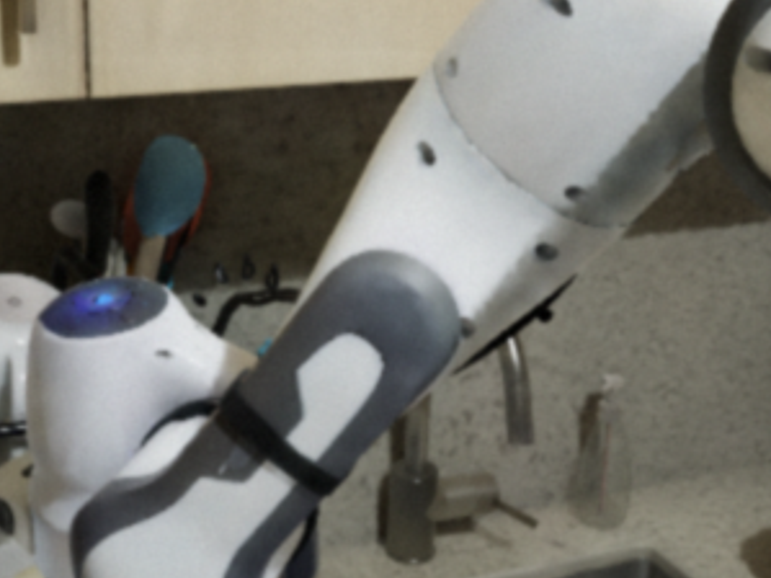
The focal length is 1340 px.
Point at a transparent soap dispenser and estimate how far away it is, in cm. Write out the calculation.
Location: (604, 470)
Edge pixels: (600, 528), (610, 423)
Span in the image = √((610 − 600)² + (528 − 423)²) = 105 px
Physical span ≈ 12.6 cm
Distance = focal length × physical span / span in the image = 1340 × 12.6 / 105 = 160.8 cm
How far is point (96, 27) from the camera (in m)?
0.913
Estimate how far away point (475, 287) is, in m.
0.543
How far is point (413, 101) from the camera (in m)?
0.558
